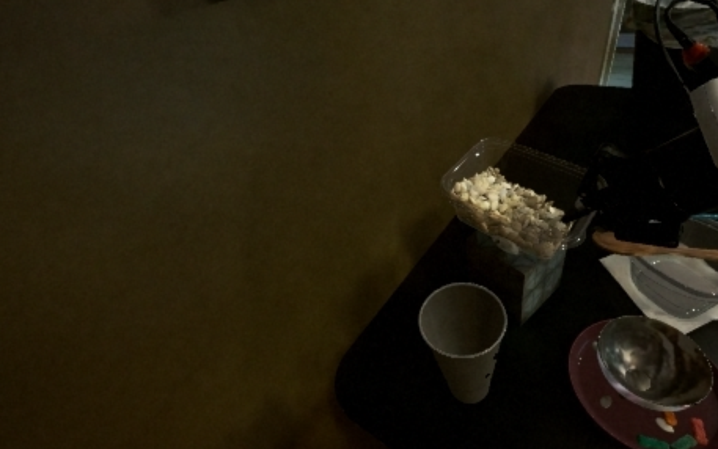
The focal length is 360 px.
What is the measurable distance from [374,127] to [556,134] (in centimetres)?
68.1

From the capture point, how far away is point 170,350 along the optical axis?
36.7 centimetres

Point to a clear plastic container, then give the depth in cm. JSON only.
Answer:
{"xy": [547, 181], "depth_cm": 46.6}

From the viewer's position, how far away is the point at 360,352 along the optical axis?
590 mm

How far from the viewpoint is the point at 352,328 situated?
0.59 m

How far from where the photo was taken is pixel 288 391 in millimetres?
514

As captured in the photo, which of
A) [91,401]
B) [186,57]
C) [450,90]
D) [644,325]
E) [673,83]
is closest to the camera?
[186,57]

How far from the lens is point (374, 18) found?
0.44 metres

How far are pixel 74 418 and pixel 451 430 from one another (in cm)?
39.9

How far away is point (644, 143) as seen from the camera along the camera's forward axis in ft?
2.60

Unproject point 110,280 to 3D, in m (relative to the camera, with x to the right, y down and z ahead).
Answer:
(-0.191, 0.045, 0.312)

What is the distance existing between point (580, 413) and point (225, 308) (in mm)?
460

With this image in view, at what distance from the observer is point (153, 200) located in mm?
318

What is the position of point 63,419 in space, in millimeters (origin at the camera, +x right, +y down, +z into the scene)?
(-229, 156, 317)

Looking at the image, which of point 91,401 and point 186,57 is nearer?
point 186,57

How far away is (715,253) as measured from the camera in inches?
17.05

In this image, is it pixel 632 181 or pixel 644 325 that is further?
pixel 644 325

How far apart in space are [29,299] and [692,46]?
576mm

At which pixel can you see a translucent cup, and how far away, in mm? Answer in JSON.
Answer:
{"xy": [465, 339], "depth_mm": 485}

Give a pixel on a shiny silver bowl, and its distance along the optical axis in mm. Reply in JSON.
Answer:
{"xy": [681, 372], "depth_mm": 405}
